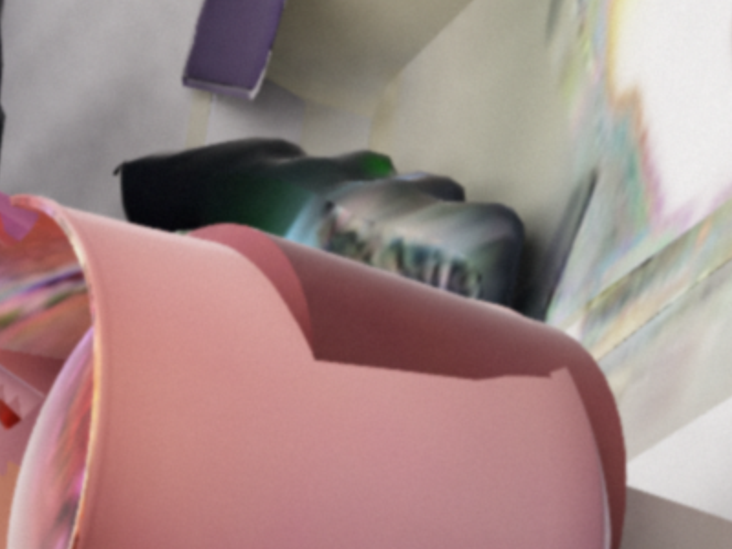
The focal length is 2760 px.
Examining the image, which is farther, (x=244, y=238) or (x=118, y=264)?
(x=244, y=238)

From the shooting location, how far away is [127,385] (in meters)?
0.545

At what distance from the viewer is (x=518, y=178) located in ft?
3.767

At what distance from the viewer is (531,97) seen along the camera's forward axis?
1.164 metres

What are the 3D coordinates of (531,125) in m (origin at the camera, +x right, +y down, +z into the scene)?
(0.069, -0.062, 1.155)

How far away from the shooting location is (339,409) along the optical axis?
57.2 centimetres

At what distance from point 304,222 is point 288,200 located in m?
0.015

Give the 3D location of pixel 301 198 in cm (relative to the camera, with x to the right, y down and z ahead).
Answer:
(-2.6, -3.1, 111.6)

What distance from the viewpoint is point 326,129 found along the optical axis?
129.8 centimetres

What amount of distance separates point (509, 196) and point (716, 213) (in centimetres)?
33.0

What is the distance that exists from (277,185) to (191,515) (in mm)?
589

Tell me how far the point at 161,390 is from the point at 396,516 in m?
0.057

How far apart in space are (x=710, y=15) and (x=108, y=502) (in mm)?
565

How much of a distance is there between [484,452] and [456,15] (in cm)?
69.5

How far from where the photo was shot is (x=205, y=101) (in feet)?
4.208

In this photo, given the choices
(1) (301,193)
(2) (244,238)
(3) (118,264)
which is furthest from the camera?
(1) (301,193)

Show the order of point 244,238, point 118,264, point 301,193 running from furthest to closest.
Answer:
point 301,193, point 244,238, point 118,264

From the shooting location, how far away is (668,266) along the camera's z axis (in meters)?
0.837

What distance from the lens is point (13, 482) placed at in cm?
67.7

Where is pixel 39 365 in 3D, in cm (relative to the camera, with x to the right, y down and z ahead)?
(-8.0, 2.2, 67.7)

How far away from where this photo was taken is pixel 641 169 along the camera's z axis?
41.60 inches

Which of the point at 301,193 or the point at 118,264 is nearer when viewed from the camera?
the point at 118,264
